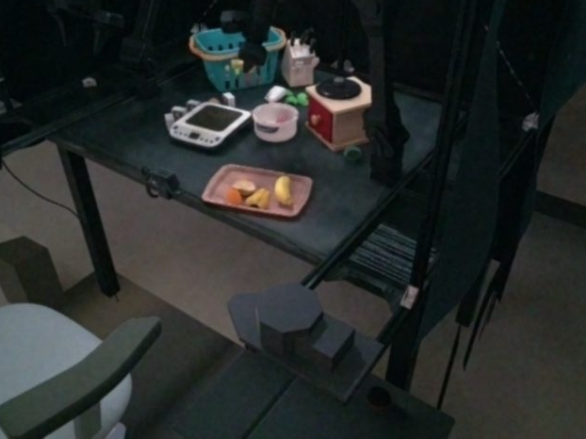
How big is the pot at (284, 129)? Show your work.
Actual span ≈ 10.7 cm
Opposite edges: (254, 122), (296, 122)
Apparent span = 296 - 254 = 42 px
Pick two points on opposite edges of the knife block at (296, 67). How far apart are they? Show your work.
Actual span ≈ 12.0 cm
Opposite edges: (295, 86), (299, 45)
Apparent span = √((299 - 295)² + (86 - 45)²) = 41 px
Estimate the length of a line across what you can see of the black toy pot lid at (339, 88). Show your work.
Actual span ≈ 11.3 cm
Opposite edges: (315, 88), (361, 88)
Apparent span = 361 - 315 = 46 px
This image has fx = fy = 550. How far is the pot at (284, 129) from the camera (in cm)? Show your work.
Depth = focal length · actual span / apparent span = 550 · 10.7 / 42 = 140.1 cm
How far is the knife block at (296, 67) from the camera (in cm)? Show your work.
Depth = focal length · actual span / apparent span = 550 · 12.0 / 41 = 161.0 cm
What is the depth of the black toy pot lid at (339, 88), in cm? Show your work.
Depth = focal length · actual span / apparent span = 550 · 11.3 / 46 = 135.1 cm
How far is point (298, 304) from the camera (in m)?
0.842
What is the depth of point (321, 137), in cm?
138.2
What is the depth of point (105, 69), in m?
1.696
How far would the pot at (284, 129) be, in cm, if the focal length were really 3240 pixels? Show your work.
Depth = focal length · actual span / apparent span = 3240 · 10.7 / 42 = 825.4 cm
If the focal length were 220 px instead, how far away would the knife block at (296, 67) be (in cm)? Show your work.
Depth = focal length · actual span / apparent span = 220 · 12.0 / 41 = 64.4 cm
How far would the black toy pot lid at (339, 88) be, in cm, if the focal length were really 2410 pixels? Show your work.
Depth = focal length · actual span / apparent span = 2410 · 11.3 / 46 = 592.0 cm
